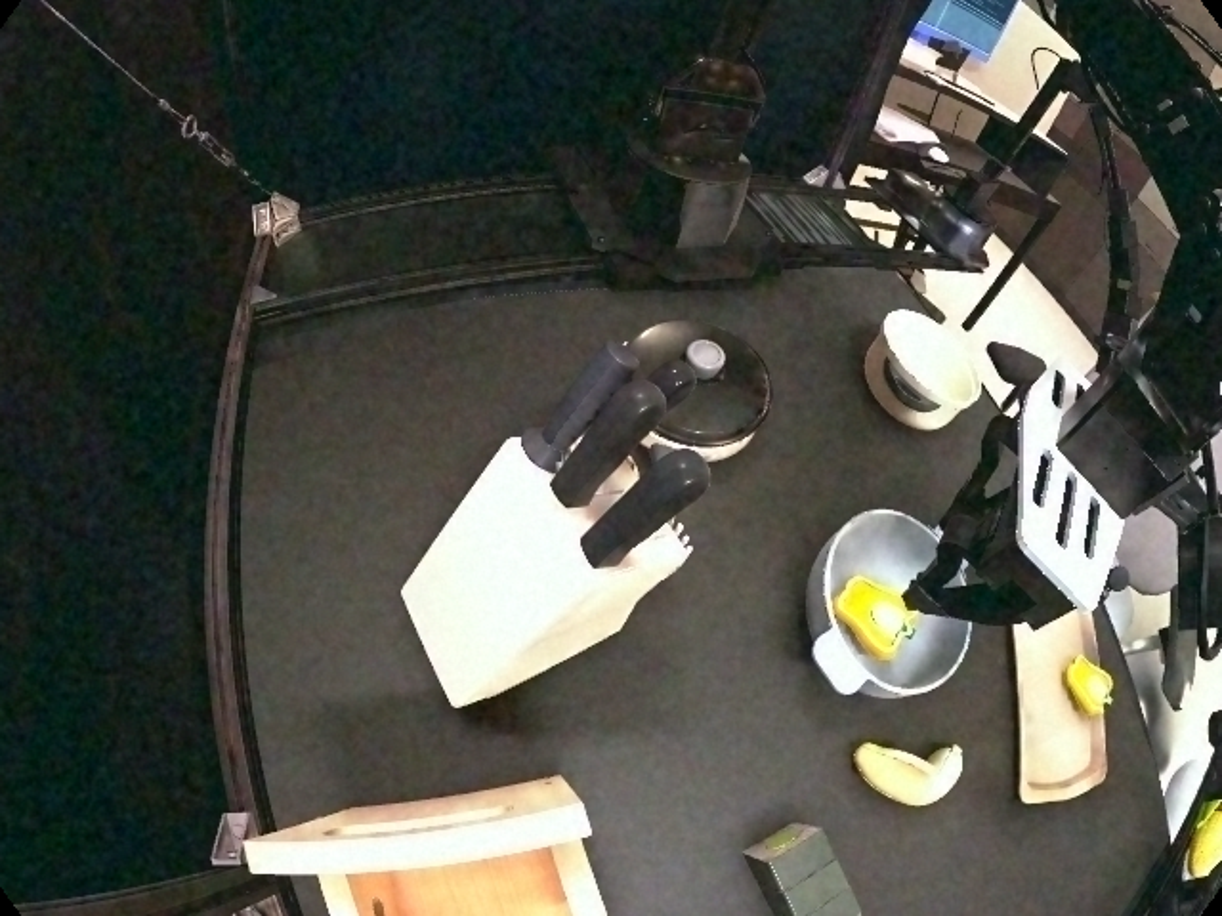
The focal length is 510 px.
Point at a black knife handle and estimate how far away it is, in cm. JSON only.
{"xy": [613, 542], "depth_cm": 17.0}
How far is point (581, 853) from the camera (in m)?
0.172
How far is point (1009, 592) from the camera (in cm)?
15.7
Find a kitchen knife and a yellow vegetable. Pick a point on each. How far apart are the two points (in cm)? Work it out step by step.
Kitchen knife: at (613, 424), depth ≈ 17.3 cm
Yellow vegetable: at (881, 607), depth ≈ 29.8 cm
Offset across the image ≈ 20.9 cm
Depth offset = 29.8 − 17.3 = 12.5 cm
Straight-line distance = √(offset across the image² + depth offset²) = √(20.9² + 12.5²) = 24.4 cm
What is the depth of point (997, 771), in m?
0.261
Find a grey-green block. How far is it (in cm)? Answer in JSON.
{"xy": [791, 901], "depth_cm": 18.7}
